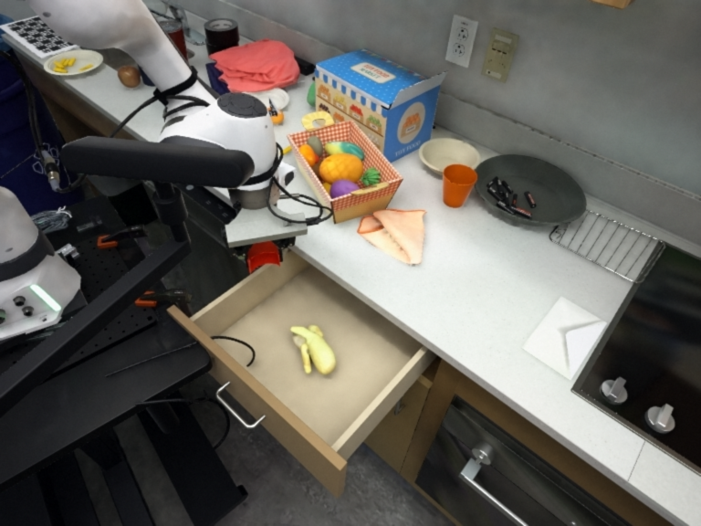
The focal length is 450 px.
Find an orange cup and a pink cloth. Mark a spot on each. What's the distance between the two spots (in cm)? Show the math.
Orange cup: pixel (455, 178), depth: about 108.9 cm
Pink cloth: pixel (253, 63), depth: about 143.1 cm
Offset in the image plane: about 71.2 cm
Depth offset = 143.1 - 108.9 = 34.2 cm
Total distance = sqrt(offset in the image plane^2 + depth offset^2) = sqrt(71.2^2 + 34.2^2) = 79.0 cm
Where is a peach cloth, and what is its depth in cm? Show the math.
Location: (396, 242)
Edge pixels: (356, 232), (424, 237)
Apparent size = sqrt((424 - 356)^2 + (237 - 232)^2) = 68 px
Real size: about 15.1 cm
Depth = focal length * real size / apparent size = 450 * 15.1 / 68 = 99.9 cm
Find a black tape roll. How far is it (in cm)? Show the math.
Location: (217, 33)
Edge pixels: (205, 34), (238, 30)
Apparent size = sqrt((238 - 205)^2 + (34 - 30)^2) = 33 px
Real size: about 11.0 cm
Depth = focal length * real size / apparent size = 450 * 11.0 / 33 = 150.0 cm
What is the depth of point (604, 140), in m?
1.04
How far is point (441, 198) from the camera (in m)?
1.11
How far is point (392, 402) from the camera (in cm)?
89.4
